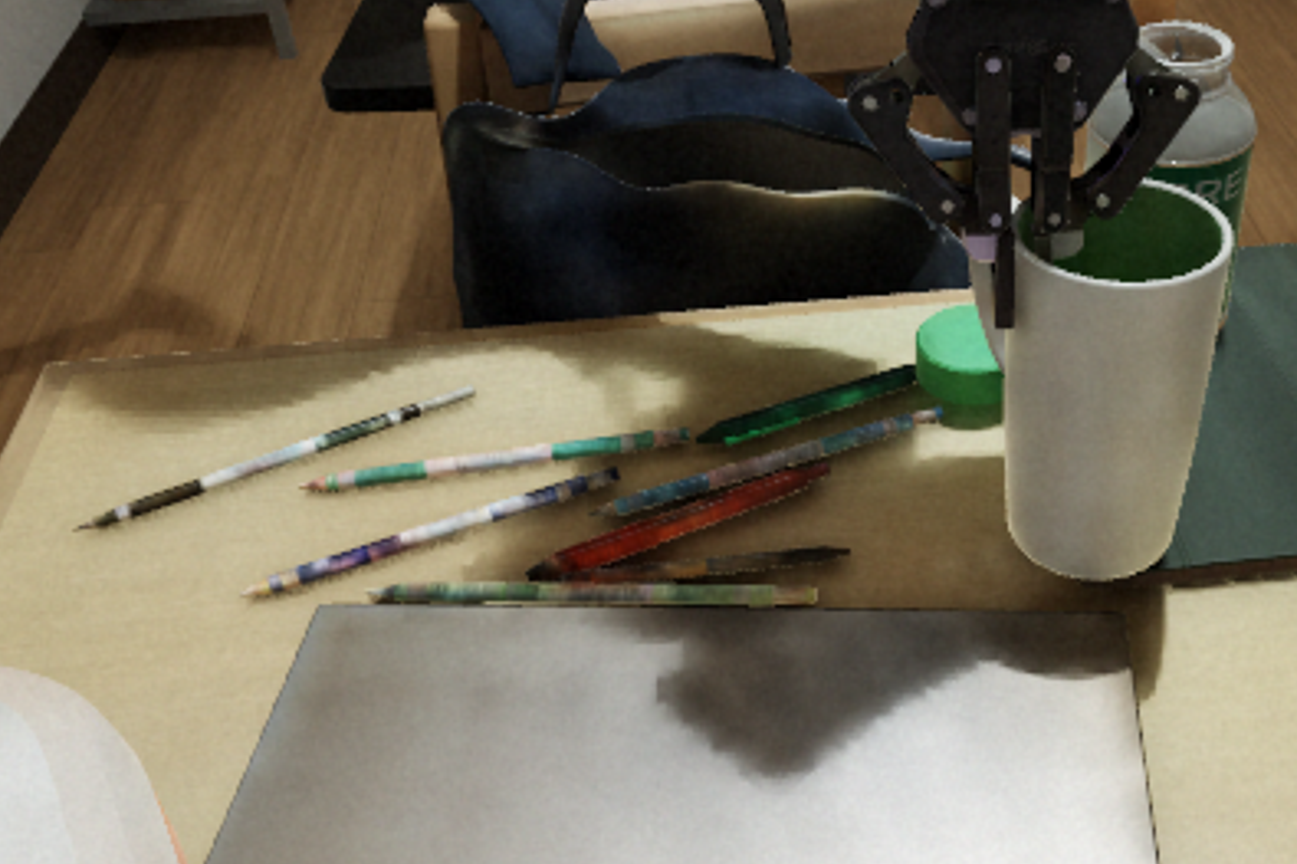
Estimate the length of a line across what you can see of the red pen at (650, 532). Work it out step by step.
Physical size ~ 15.4 cm
Edges: (525, 578), (830, 467)
Size in pixels = sqrt((830 - 525)**2 + (578 - 467)**2) = 325 px
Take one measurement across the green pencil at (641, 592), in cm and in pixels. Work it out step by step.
Physical size ~ 20.2 cm
Edges: (365, 592), (817, 592)
Size in pixels = 817 - 365 = 452 px
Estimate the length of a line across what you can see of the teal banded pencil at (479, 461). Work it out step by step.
Physical size ~ 18.9 cm
Edges: (299, 486), (689, 434)
Size in pixels = sqrt((689 - 299)**2 + (486 - 434)**2) = 393 px
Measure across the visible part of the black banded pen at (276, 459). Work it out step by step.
Physical size ~ 19.8 cm
Edges: (72, 531), (472, 390)
Size in pixels = sqrt((472 - 72)**2 + (531 - 390)**2) = 424 px
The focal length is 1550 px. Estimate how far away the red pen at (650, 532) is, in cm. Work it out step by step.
Distance from the camera = focal length * physical size / size in pixels = 1550 * 15.4 / 325 = 73.4 cm
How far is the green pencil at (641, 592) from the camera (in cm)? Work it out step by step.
Distance from the camera = focal length * physical size / size in pixels = 1550 * 20.2 / 452 = 69.3 cm
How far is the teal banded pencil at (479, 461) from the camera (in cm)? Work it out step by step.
Distance from the camera = focal length * physical size / size in pixels = 1550 * 18.9 / 393 = 74.5 cm
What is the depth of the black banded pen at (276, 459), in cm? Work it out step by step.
Distance from the camera = focal length * physical size / size in pixels = 1550 * 19.8 / 424 = 72.4 cm
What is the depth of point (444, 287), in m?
2.303
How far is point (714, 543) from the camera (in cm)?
72.2
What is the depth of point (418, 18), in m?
1.153
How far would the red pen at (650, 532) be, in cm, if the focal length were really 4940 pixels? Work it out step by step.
Distance from the camera = focal length * physical size / size in pixels = 4940 * 15.4 / 325 = 234.1 cm
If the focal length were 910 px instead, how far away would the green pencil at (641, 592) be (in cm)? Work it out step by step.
Distance from the camera = focal length * physical size / size in pixels = 910 * 20.2 / 452 = 40.7 cm
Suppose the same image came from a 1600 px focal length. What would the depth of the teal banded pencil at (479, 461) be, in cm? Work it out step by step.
Distance from the camera = focal length * physical size / size in pixels = 1600 * 18.9 / 393 = 76.9 cm
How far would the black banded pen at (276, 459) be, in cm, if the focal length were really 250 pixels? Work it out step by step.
Distance from the camera = focal length * physical size / size in pixels = 250 * 19.8 / 424 = 11.7 cm
